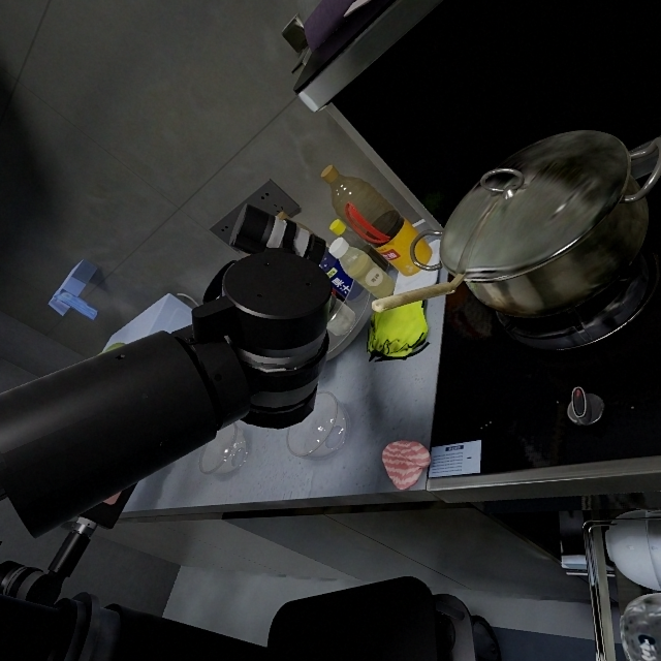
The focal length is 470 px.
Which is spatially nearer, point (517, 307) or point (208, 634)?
point (517, 307)

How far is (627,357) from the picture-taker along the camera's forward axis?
23.12 inches

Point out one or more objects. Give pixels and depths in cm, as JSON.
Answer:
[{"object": "yellow-green oven gloves", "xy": [399, 334], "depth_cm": 91.1}, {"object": "large sauce bottle", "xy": [387, 232], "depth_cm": 92.5}, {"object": "steel pot", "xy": [590, 253], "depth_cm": 54.1}, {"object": "pot lid", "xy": [536, 208], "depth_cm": 56.9}, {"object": "small juice bottle", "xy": [360, 260], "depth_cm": 96.4}]

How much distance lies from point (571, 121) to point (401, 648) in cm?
104.9

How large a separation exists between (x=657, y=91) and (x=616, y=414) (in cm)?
46.2

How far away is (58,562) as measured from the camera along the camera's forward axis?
3.388 feet

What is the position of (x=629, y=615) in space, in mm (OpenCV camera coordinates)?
(434, 413, 688)

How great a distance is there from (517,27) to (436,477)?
0.632 m

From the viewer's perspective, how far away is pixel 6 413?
0.318m

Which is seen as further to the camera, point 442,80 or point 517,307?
point 442,80

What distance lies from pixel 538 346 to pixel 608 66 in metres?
0.396

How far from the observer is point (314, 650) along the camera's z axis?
1.149 metres

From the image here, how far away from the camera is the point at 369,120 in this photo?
31.13 inches

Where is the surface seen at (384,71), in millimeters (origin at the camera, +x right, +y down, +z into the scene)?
(83, -395, 723)

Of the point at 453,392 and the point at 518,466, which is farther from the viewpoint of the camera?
the point at 453,392

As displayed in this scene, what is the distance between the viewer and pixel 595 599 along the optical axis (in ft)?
2.470

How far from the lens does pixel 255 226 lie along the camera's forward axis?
2.218ft

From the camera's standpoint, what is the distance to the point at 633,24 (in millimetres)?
609
